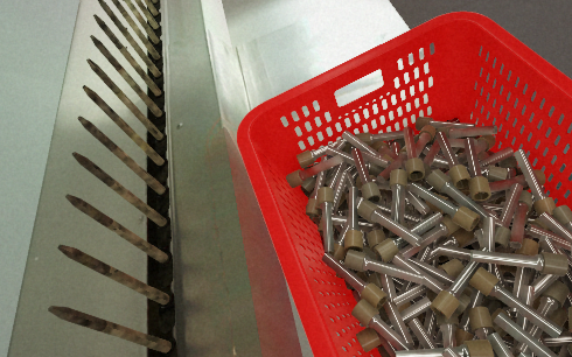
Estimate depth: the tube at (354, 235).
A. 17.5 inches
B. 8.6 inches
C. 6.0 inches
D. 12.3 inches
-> A. 17.5 inches
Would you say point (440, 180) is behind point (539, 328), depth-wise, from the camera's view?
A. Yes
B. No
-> A. Yes
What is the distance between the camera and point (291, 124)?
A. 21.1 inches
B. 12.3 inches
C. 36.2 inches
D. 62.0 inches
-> A. 21.1 inches
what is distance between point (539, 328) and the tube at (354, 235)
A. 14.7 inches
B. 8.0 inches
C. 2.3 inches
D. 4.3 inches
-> B. 8.0 inches
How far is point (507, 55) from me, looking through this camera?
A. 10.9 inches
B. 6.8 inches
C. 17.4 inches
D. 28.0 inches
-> C. 17.4 inches
